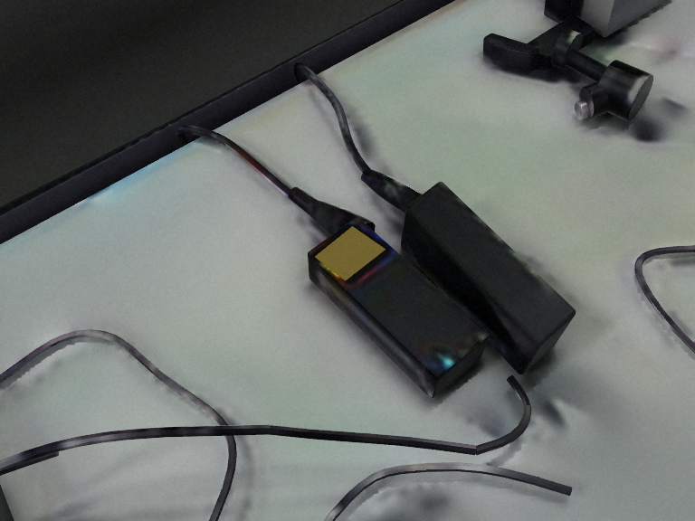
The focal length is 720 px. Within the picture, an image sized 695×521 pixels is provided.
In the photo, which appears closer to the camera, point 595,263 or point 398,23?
point 595,263

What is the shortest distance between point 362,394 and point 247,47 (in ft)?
0.960

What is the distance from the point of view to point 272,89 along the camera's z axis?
555 mm

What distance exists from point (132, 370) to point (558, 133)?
1.042 ft

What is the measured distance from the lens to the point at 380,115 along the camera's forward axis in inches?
20.27

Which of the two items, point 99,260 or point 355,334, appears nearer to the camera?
point 355,334

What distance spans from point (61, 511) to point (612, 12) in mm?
479

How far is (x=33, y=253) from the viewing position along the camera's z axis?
48.3 centimetres

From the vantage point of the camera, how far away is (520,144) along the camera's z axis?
0.488m

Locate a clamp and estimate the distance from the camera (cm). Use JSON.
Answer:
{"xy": [623, 90], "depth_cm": 46.6}

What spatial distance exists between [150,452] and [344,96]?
0.924ft

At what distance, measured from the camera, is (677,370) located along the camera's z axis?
396mm

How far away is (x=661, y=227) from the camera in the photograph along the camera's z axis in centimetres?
44.3

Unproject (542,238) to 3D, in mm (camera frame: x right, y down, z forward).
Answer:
(121, -14, 448)

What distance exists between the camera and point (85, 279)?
468mm

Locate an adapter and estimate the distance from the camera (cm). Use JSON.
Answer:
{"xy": [498, 274], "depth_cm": 38.7}

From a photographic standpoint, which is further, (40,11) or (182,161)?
(40,11)

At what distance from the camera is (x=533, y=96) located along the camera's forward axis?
0.509m

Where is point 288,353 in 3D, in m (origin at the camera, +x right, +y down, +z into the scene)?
(-0.035, 0.055, 0.426)
